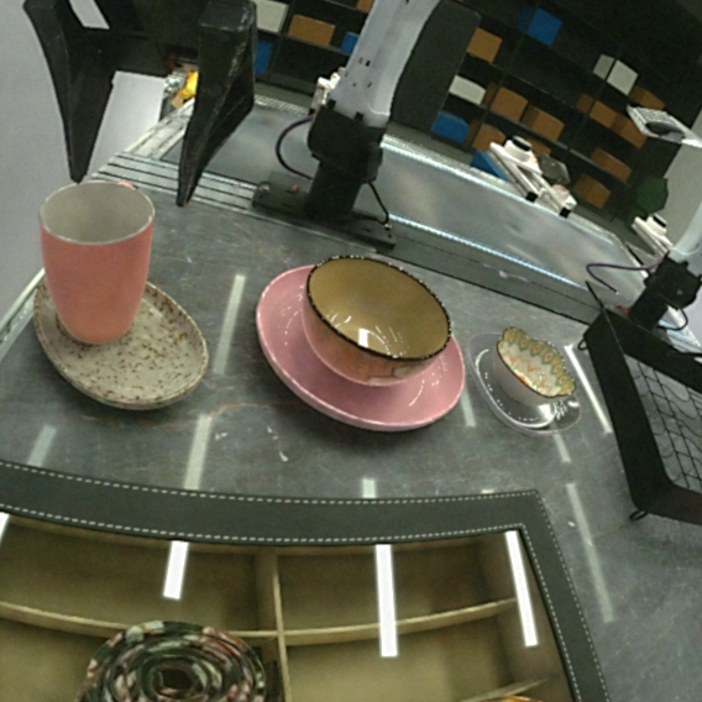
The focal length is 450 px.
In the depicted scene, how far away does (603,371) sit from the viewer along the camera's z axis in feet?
1.618

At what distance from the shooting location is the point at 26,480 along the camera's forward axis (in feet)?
0.533

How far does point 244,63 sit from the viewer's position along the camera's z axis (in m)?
0.183

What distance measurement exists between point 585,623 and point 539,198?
1.160 meters

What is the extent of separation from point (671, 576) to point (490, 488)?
0.245 m

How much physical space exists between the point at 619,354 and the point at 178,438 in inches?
18.76

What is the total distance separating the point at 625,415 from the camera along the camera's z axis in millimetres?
428

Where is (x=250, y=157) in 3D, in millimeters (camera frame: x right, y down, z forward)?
(-160, -305, 655)

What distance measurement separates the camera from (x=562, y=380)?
452mm

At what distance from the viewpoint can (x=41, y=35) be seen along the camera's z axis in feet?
0.482

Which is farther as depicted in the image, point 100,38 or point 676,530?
point 676,530

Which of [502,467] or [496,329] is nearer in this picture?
[502,467]

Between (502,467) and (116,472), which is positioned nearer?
(116,472)

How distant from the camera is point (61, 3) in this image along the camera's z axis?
0.133m

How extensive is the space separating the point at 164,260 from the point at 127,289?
0.509 feet

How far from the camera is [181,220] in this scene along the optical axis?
1.569 feet

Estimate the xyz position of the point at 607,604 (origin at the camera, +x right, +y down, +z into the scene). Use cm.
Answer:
(22.1, 22.4, 30.5)
